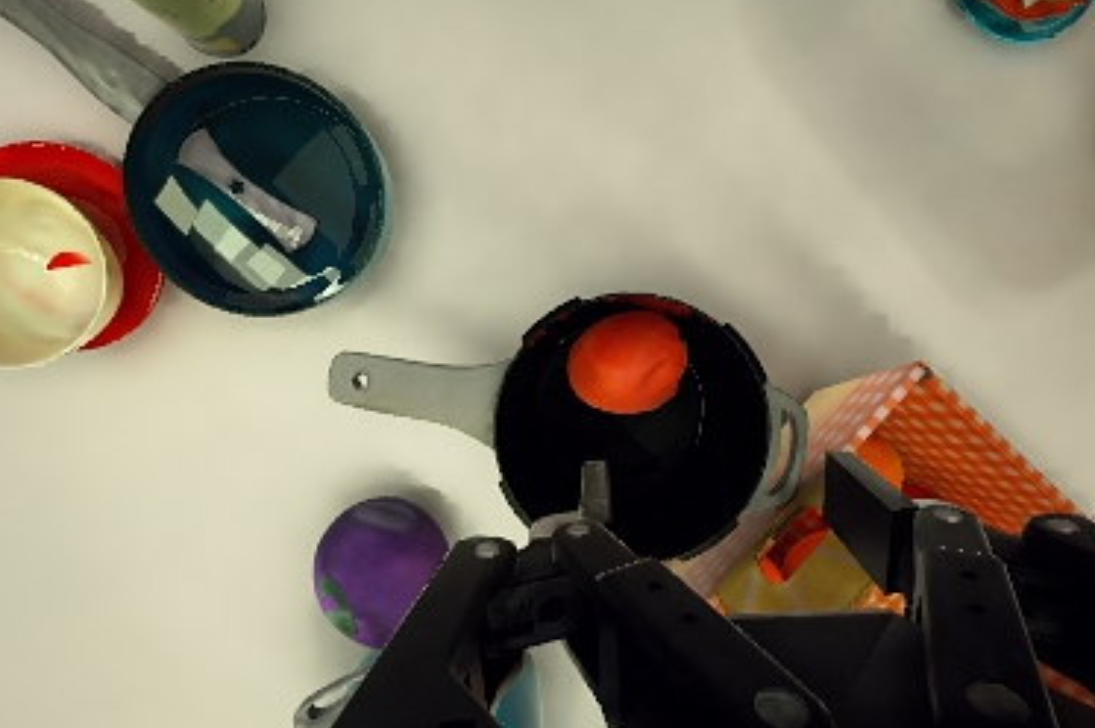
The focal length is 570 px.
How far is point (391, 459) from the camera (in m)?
0.31
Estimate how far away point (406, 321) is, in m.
0.30
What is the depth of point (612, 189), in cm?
30.2
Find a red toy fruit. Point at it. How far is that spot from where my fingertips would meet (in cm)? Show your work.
Where the fingertips would meet: at (710, 481), depth ≈ 17.0 cm
Red toy fruit: at (626, 368), depth ≈ 25.4 cm
Forward = object depth − fingertip depth = 25.4 − 17.0 = 8.4 cm
Right of the fingertips ≈ -1.8 cm
Down from the fingertips ≈ -3.6 cm
Straight-line distance = √(forward² + right² + down²) = √(8.4² + (-1.8)² + (-3.6)²) = 9.3 cm
